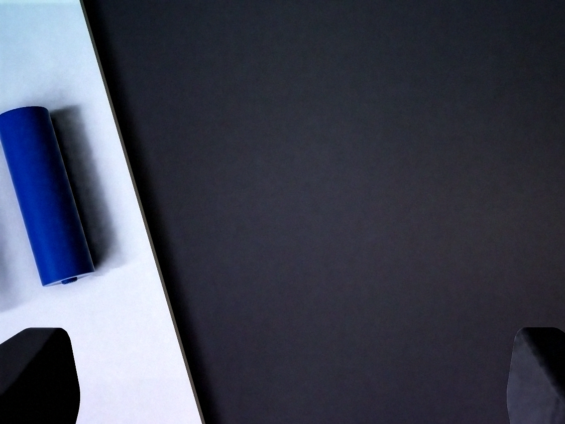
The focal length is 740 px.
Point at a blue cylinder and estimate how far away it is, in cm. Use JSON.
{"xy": [32, 125], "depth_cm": 20.7}
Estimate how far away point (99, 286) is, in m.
0.220
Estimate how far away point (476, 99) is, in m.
0.234
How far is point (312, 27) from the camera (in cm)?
23.3
